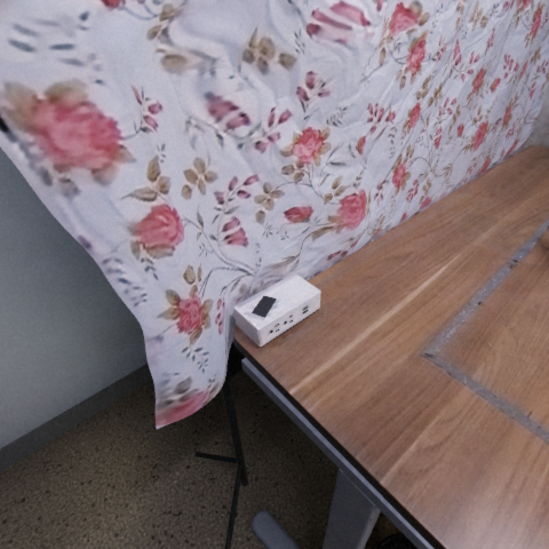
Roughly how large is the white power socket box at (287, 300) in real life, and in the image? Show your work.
Real span ≈ 14.6 cm
Edges: (242, 330), (313, 284)
Apparent span = sqrt((313 - 242)^2 + (330 - 284)^2) = 85 px
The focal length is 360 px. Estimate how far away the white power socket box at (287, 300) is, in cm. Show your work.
Distance from the camera = focal length * real span / apparent span = 360 * 14.6 / 85 = 61.8 cm
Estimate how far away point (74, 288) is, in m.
1.10
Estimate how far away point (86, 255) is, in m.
1.08
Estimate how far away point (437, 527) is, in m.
0.41
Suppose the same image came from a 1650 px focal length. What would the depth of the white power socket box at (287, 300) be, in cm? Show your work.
Distance from the camera = focal length * real span / apparent span = 1650 * 14.6 / 85 = 283.4 cm
